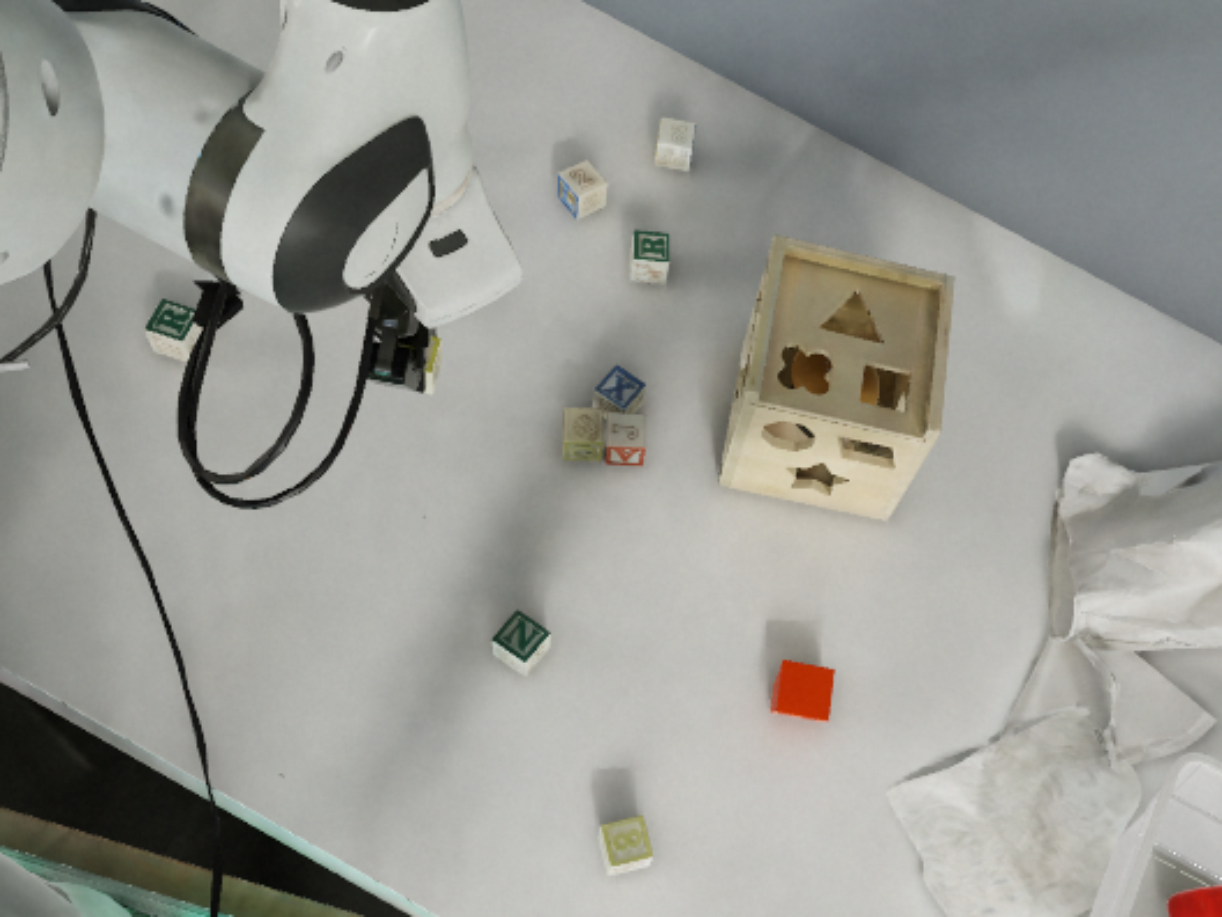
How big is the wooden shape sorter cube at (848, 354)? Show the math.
Real span ≈ 19.5 cm
Edge pixels: (817, 506), (869, 257)
Span in the image = √((869 - 817)² + (506 - 257)²) = 254 px
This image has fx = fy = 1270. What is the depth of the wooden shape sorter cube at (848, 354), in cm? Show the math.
Distance = focal length × real span / span in the image = 1270 × 19.5 / 254 = 97.5 cm
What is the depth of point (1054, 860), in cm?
93.3
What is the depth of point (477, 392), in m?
1.01
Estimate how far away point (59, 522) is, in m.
0.91
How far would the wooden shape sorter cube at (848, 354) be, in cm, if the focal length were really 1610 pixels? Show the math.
Distance = focal length × real span / span in the image = 1610 × 19.5 / 254 = 123.6 cm
